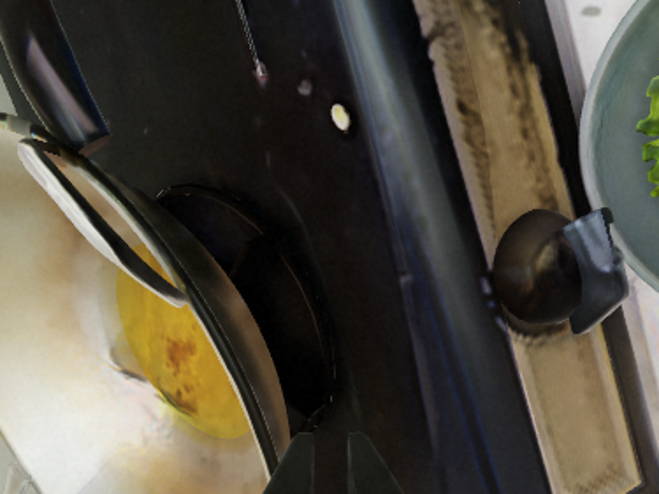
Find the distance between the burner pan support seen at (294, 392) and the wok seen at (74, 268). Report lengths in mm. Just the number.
164
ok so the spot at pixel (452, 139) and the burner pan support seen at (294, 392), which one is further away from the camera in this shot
burner pan support seen at (294, 392)
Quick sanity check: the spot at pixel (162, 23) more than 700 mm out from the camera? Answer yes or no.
No
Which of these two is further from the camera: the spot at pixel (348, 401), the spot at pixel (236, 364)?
spot at pixel (348, 401)
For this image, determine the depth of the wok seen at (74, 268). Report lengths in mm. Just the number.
384
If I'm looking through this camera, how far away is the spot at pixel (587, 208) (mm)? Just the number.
294
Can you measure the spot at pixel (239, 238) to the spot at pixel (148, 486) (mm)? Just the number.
184
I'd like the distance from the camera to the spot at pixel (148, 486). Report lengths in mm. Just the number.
399
